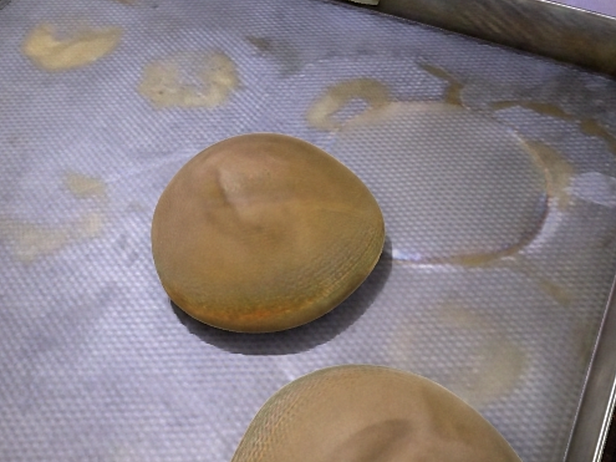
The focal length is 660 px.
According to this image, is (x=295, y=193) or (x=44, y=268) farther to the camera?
(x=44, y=268)

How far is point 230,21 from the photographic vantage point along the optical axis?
45.8 centimetres

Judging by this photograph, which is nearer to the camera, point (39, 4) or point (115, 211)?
point (115, 211)

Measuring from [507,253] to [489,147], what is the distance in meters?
0.074

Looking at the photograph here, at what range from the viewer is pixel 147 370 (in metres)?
0.302

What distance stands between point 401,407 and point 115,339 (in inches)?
5.86

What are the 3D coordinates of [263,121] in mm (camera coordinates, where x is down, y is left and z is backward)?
(-64, 26, -397)

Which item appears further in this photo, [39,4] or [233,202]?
[39,4]

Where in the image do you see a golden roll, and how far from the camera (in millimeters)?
(255, 228), 293 millimeters

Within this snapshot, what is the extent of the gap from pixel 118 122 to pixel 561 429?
0.295m

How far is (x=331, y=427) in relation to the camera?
22.5 centimetres

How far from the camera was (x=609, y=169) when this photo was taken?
360 millimetres

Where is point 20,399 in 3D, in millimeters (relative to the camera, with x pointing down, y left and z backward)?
(75, 128, -297)

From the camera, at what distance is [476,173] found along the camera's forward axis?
0.363 metres

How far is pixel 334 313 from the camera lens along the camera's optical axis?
31.4 cm

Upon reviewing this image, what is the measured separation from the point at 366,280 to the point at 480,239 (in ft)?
0.210

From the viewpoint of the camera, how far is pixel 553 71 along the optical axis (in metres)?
0.411

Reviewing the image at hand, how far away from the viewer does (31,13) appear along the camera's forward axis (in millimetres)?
474
